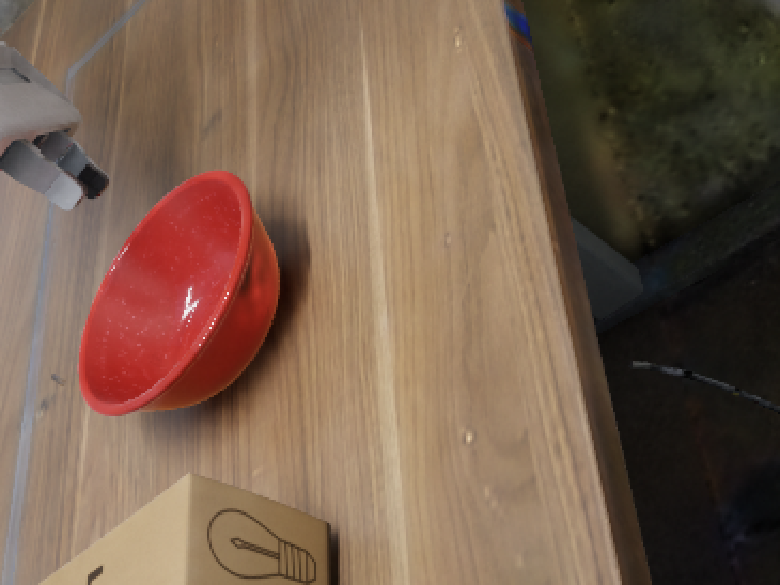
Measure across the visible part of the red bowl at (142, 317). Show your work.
Actual span ≈ 14.5 cm
Edges: (112, 415), (252, 205)
Apparent span = √((252 − 112)² + (415 − 205)²) = 252 px
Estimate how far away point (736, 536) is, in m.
1.557
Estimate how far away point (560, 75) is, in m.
1.594
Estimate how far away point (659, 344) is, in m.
1.781
